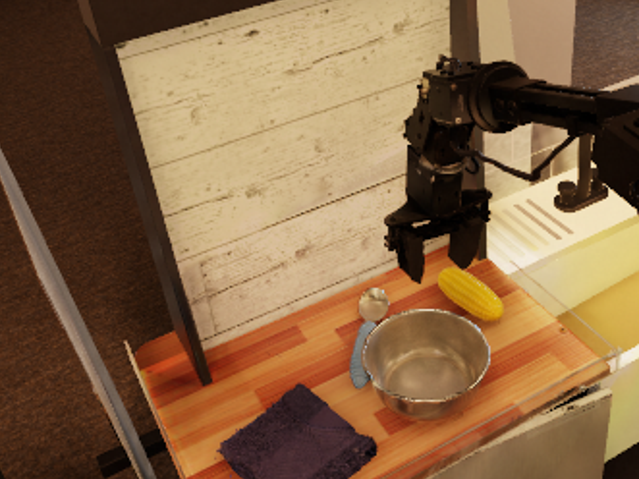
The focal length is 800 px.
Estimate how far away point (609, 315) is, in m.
0.96
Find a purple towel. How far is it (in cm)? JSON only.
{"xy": [294, 429], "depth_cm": 71.9}
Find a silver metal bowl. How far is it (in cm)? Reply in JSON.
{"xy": [406, 354], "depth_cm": 79.2}
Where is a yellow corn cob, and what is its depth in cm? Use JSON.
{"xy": [472, 300], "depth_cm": 81.6}
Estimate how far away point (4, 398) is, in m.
1.49
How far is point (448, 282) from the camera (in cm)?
84.2
